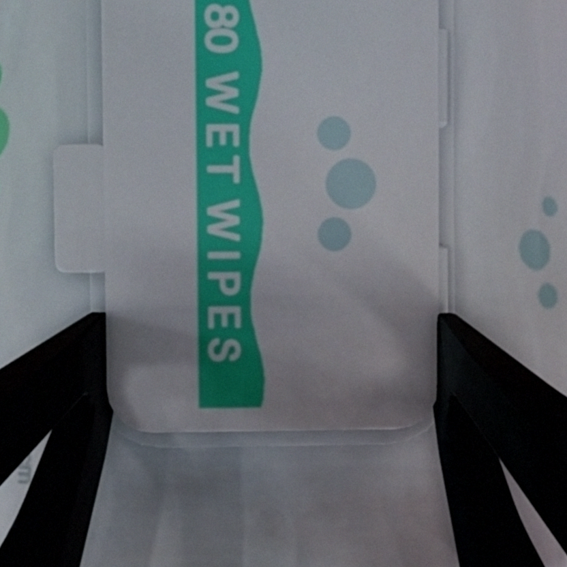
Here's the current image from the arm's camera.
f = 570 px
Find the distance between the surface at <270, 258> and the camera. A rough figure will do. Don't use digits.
four inches

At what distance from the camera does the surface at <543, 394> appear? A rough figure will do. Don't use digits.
three inches

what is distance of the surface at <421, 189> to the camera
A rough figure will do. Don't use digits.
four inches

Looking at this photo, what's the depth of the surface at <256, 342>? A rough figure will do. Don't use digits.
four inches

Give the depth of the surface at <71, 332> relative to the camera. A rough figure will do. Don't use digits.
four inches

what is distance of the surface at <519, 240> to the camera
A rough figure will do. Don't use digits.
four inches

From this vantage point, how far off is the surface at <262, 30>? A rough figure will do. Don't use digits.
four inches

